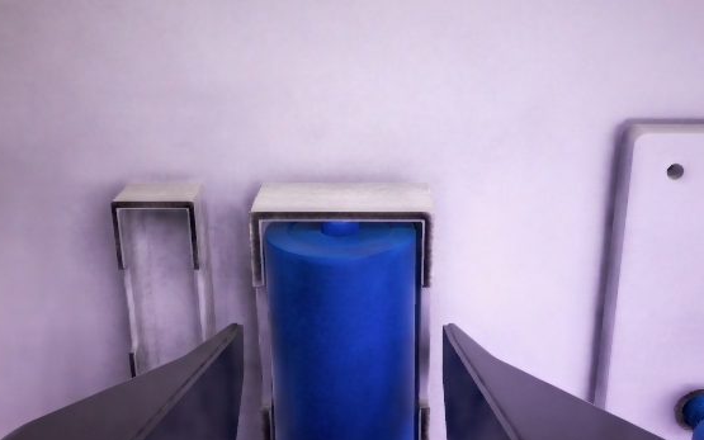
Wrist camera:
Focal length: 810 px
Pixel (114, 265) lies at roughly 20cm from the camera.
The camera is separated from pixel (691, 381) by 20cm.
Between pixel (638, 438) and pixel (138, 150), the one that comes first in depth is pixel (638, 438).
The z-distance from the camera to pixel (12, 321) is 20cm.
